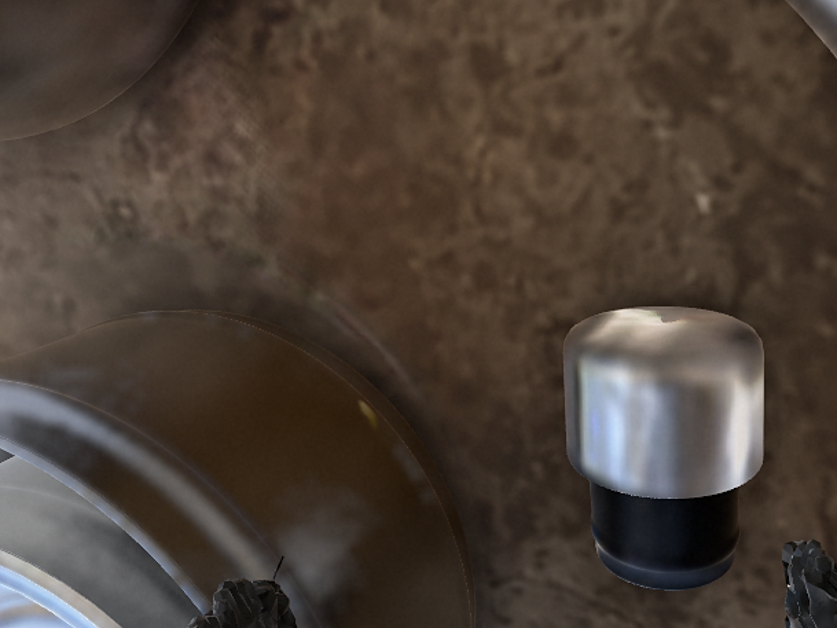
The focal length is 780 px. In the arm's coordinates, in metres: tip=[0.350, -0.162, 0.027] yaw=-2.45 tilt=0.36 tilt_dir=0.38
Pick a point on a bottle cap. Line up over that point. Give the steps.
Bottle cap: pixel (698, 385)
Going straight down, the gripper lands at: (620, 433)
Gap right in the picture ≈ 0.013 m
Gap up in the picture ≈ 0.009 m
Picture right, in the arm's axes = (cos(yaw), sin(yaw)) = (cos(-2.45), sin(-2.45)) = (-0.770, -0.638)
Picture up, in the arm's axes = (-sin(yaw), cos(yaw)) = (0.638, -0.770)
Move = gap right × picture right + gap up × picture up = 0.013 × (-0.770, -0.638) + 0.009 × (0.638, -0.770) = (-0.004, -0.015) m
Target = tip + move = (0.350, -0.162) + (-0.004, -0.015) = (0.346, -0.177) m
Length of the move = √((-0.004)² + (-0.015)²) = 0.016 m
Lined up before moving (within 0.02 m)? 0.016 < 0.02, so yes
